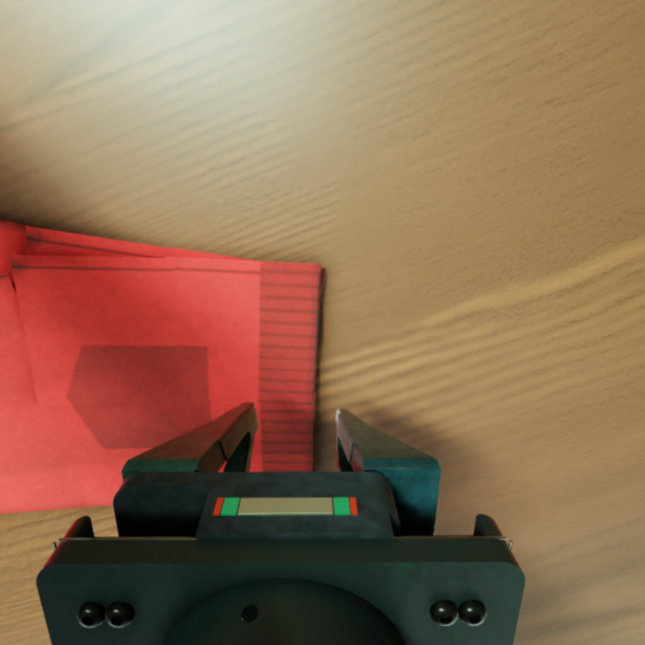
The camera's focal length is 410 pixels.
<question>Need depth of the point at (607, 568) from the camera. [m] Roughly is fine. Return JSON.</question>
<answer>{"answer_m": 0.30}</answer>
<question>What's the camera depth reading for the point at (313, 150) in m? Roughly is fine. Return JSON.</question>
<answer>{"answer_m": 0.20}</answer>
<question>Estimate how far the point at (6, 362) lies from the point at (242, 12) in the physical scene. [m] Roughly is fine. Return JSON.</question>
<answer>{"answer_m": 0.22}</answer>
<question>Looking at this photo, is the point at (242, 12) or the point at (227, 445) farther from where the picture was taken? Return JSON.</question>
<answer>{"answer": "point at (242, 12)"}</answer>
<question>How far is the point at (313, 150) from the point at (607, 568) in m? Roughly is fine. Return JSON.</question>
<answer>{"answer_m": 0.34}</answer>
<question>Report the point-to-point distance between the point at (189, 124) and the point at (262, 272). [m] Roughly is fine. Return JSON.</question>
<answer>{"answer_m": 0.08}</answer>
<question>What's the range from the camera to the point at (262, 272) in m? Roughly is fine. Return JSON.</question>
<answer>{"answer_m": 0.21}</answer>
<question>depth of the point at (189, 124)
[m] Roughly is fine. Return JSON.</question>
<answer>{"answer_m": 0.20}</answer>
